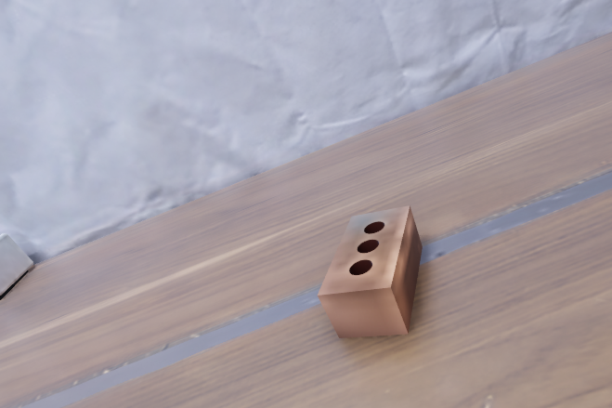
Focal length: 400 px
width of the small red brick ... 4.6 cm
